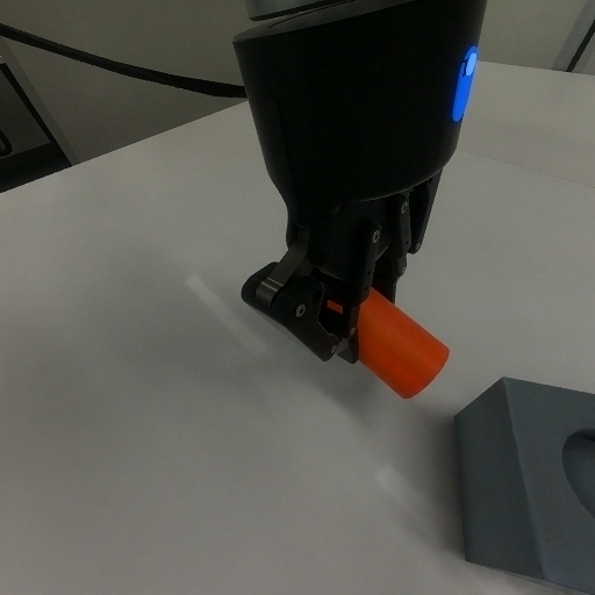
Now determine: the spot at pixel <525, 581> or the spot at pixel <571, 508>, which is farther from the camera? The spot at pixel <525, 581> is more distant.
Distance of the spot at pixel <213, 210> from the lens in metres? I'd say 0.434m.
From where this photo was taken, how far away is the spot at pixel <207, 560> in metres? I'd estimate 0.184m.
Distance of the orange cylinder @ <387, 339> from the lens in metres? Estimated at 0.175m.
Need depth of the spot at pixel <174, 41> from the camera. Use metres. Roughly 1.010m.
Can you tell if the spot at pixel <557, 551> is closer to the camera than the spot at pixel <91, 36>? (yes/no) yes
